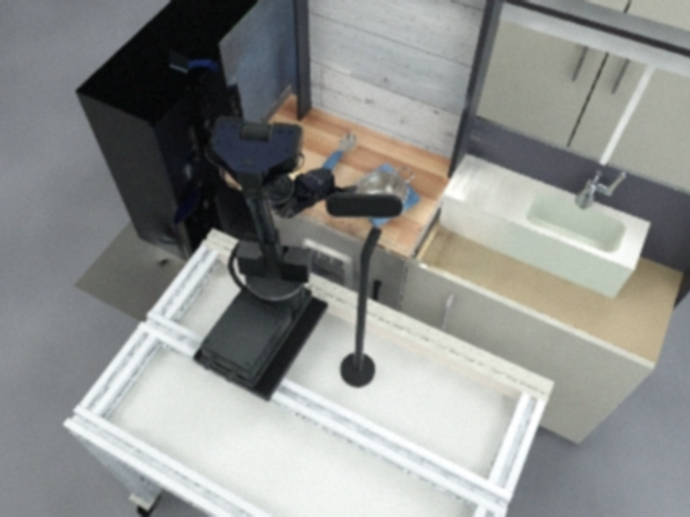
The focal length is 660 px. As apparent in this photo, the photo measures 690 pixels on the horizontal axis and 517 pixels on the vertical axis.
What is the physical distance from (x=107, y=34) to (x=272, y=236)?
5.649 ft

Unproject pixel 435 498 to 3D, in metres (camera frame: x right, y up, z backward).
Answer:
(0.133, -0.355, -0.981)

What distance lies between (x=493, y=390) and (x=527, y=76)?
96.3 centimetres

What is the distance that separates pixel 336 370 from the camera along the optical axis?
1.089 metres

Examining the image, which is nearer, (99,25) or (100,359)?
(100,359)

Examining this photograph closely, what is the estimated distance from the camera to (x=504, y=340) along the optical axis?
1283mm

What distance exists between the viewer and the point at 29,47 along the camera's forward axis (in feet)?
7.273

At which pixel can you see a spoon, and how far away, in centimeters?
[349,141], 129.5 centimeters

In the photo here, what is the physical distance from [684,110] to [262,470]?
1.284m

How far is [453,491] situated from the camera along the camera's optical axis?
3.117ft

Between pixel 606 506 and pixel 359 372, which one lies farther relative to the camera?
pixel 606 506

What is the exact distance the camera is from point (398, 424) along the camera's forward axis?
1041 millimetres

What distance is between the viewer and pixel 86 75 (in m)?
2.144

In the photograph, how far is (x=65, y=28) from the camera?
7.460 ft

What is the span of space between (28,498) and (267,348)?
81.4cm

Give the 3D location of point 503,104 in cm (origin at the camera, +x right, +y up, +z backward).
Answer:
(43.2, 42.2, -182.1)

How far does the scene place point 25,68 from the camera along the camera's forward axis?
7.083ft

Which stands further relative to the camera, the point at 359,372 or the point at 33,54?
the point at 33,54
